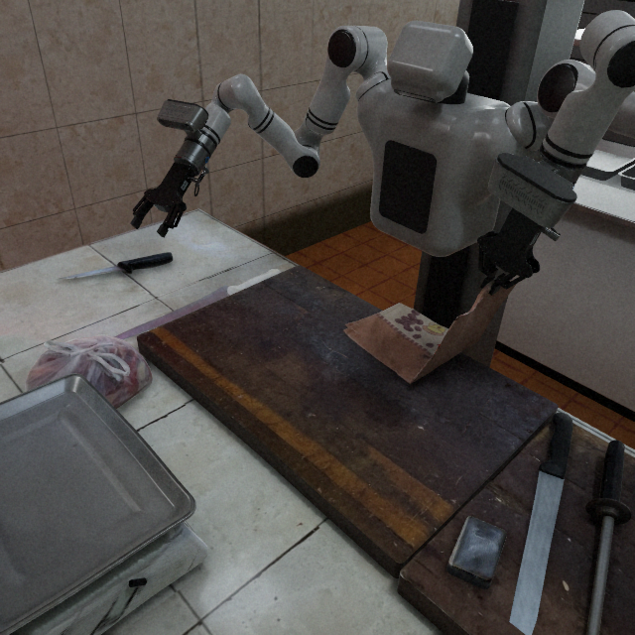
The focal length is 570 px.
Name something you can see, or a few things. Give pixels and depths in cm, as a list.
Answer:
- printed cloth (417, 342): 103.7 cm
- silver bladed knife (538, 520): 73.4 cm
- honing steel (611, 475): 75.9 cm
- grey rounded block (485, 549): 68.1 cm
- small knife (132, 266): 128.9 cm
- wooden cutting board (393, 488): 77.5 cm

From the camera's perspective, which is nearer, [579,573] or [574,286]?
[579,573]

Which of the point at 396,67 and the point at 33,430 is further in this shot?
the point at 396,67

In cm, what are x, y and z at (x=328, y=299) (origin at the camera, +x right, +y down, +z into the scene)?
(2.3, -3.7, 116.3)

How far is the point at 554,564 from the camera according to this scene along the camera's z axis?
0.690 metres

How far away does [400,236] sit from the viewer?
3.657 ft

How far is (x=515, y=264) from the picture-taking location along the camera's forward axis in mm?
773

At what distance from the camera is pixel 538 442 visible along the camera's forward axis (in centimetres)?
85.2

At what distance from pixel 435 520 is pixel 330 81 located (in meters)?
0.836

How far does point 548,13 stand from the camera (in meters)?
0.961

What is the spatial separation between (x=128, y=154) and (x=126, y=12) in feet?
1.692

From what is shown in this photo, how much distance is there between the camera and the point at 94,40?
2.066m

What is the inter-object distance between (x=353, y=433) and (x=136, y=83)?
1.913m

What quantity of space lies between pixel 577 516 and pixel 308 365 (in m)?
0.462

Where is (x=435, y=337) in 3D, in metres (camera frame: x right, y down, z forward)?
(0.214, 0.037, 1.047)

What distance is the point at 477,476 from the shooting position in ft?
2.615

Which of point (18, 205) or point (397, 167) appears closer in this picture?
point (397, 167)

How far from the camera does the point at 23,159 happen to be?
2070mm
